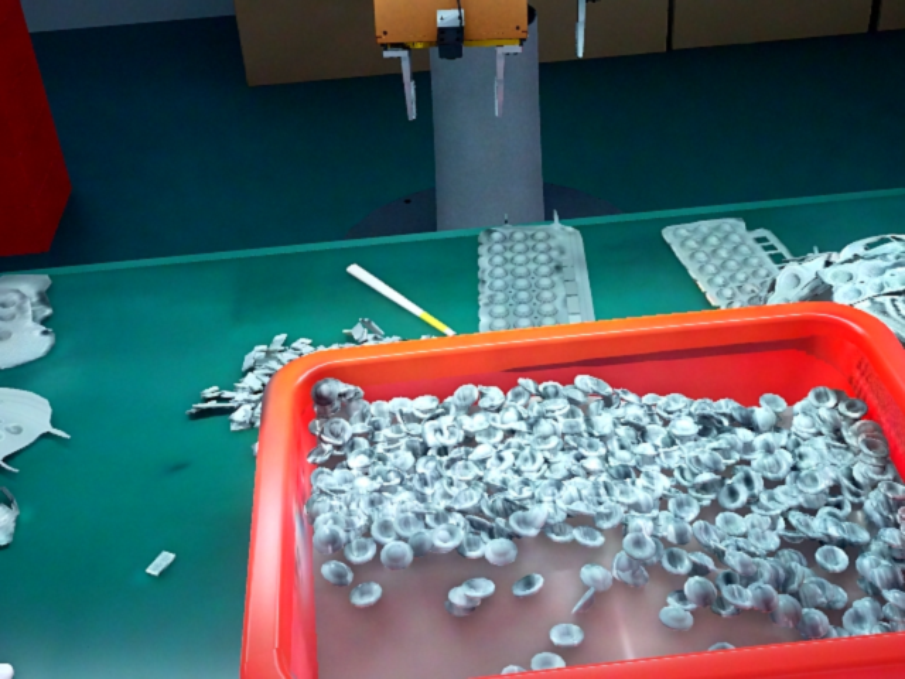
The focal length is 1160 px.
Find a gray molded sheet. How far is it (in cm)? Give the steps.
Location: (505, 277)
Endpoints: (477, 274), (586, 264)
Size in the image = sqrt((586 - 477)**2 + (274 - 264)**2) = 109 px
Physical size ~ 11.2 cm
Depth = focal length * physical size / size in the image = 1160 * 11.2 / 109 = 119.2 cm
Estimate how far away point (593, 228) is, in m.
1.246
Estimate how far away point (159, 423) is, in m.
1.016
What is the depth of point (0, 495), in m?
0.950
